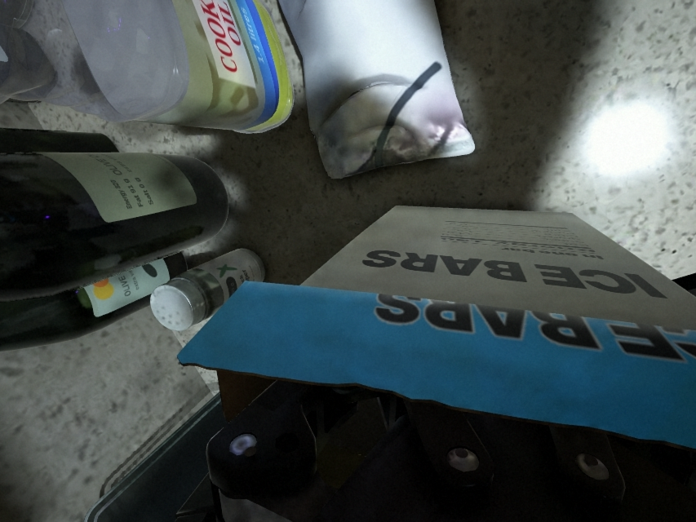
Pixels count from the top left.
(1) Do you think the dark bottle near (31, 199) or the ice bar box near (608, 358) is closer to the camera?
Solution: The ice bar box.
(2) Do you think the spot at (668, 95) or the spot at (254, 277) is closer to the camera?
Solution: The spot at (668, 95).
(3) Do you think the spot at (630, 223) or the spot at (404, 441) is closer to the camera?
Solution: The spot at (404, 441).
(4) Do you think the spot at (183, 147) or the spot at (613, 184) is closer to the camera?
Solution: The spot at (613, 184).
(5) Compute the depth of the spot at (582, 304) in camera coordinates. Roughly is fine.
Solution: About 0.11 m.
